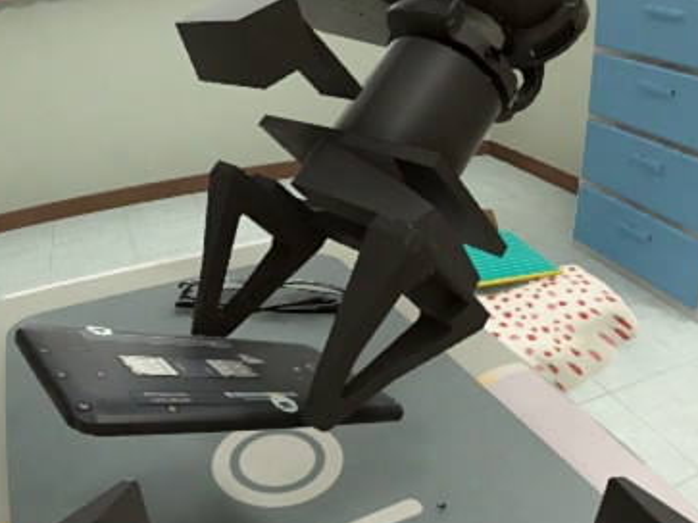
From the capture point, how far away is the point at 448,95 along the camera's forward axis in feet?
0.79

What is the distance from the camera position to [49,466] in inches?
12.74

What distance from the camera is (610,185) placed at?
185.0cm

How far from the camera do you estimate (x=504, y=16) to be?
0.875 feet

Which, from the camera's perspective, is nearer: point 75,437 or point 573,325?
point 75,437

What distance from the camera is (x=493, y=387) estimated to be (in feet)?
1.30

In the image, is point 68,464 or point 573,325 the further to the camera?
point 573,325

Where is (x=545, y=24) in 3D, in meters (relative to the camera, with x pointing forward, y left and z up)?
(0.265, -0.089, 0.110)

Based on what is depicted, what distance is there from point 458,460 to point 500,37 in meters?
0.22

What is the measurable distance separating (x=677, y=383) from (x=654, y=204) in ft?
1.88

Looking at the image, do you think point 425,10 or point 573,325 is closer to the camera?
point 425,10

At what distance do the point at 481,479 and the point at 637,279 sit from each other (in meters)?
1.72

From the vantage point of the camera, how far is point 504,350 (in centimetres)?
43.7

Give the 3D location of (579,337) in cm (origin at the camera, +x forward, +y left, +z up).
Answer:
(132.3, -51.3, -16.1)

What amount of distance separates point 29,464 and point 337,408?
0.722 ft

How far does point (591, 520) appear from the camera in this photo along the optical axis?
11.23 inches

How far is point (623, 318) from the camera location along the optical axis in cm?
146.3
